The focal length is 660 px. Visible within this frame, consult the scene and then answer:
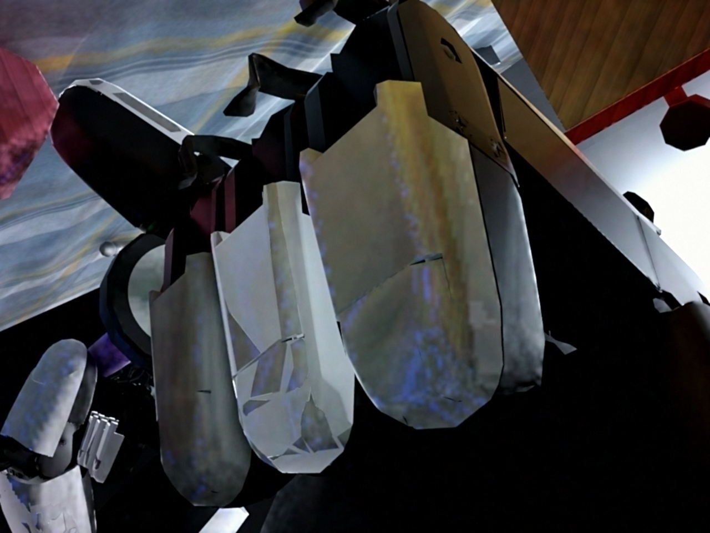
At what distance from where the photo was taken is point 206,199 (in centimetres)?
10.8

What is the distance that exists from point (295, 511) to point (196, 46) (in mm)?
115

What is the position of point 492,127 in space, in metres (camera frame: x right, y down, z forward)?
(0.015, -0.015, 0.072)

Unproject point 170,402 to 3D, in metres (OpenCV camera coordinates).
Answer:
(-0.024, 0.018, 0.085)

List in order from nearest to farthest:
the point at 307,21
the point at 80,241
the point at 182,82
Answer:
the point at 307,21 < the point at 182,82 < the point at 80,241

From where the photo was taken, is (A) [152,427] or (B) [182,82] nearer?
(B) [182,82]

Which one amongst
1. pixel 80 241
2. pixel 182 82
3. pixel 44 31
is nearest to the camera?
pixel 44 31

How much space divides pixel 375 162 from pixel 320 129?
0.016 metres

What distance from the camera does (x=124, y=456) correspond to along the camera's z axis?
344 mm

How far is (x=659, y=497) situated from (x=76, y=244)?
28.0 cm

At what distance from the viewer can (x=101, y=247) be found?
31.3 centimetres

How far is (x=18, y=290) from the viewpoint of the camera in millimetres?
317

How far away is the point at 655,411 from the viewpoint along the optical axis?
0.072 metres

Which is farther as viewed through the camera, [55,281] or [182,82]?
[55,281]

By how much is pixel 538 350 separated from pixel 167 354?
0.050m

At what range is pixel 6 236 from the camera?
0.750ft

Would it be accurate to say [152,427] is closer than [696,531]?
No

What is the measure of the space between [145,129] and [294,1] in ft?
0.225

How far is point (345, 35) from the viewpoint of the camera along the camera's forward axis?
20.9 centimetres

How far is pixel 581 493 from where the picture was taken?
0.230 feet

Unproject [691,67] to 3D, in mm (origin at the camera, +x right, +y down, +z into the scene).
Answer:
(70, -41, 138)

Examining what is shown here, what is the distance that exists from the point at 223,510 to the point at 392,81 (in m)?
0.316

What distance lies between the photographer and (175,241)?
10.5cm
